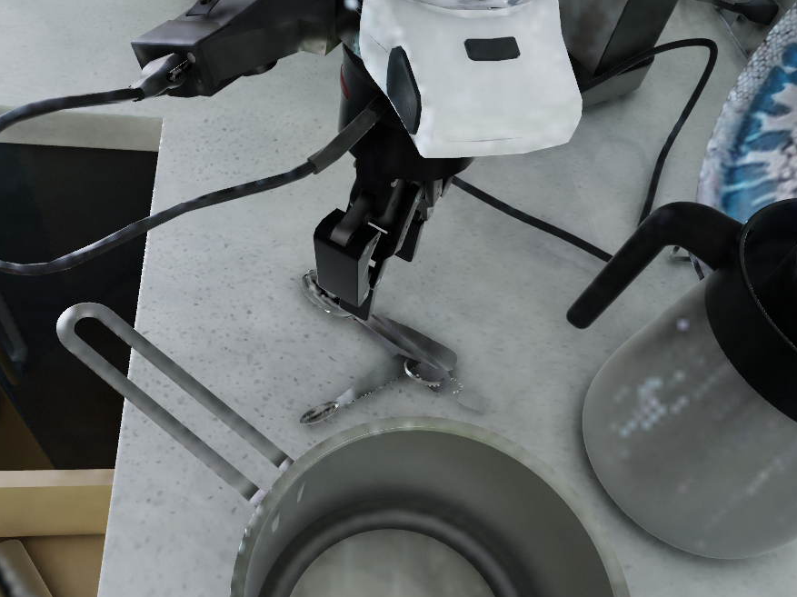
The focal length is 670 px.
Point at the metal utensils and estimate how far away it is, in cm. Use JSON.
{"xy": [429, 369], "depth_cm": 46.2}
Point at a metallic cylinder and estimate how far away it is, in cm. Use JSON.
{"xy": [13, 568], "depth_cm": 49.2}
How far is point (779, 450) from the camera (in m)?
0.33
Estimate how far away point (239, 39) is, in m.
0.28
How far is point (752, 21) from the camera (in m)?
0.72
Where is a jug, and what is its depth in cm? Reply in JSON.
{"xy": [742, 434], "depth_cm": 33.7}
